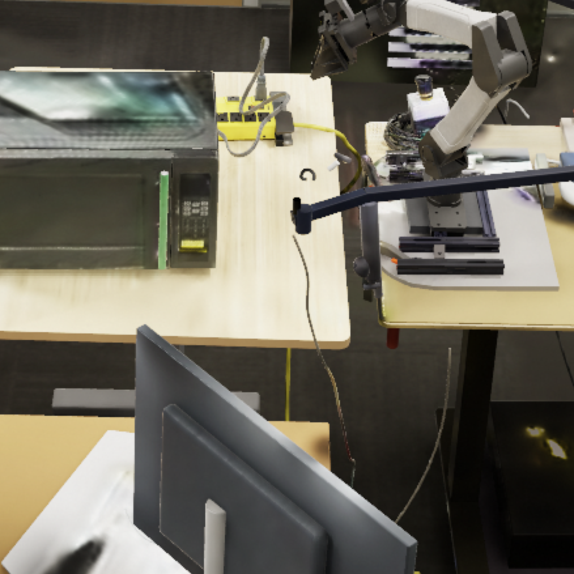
Q: What is the distance between the black microwave near (56, 162) and the grey cable near (263, 49), measured point to point? Measure in feet.
A: 2.2 ft
Q: How far does the camera sit from the black microwave near (56, 162)? Measure in feet.
A: 11.3 ft
Q: Now determine: pixel (334, 565) or the grey cable near (263, 49), which is farther from the camera?
A: the grey cable near (263, 49)
Q: farther from camera: pixel (515, 259) or pixel (107, 562)?
A: pixel (515, 259)
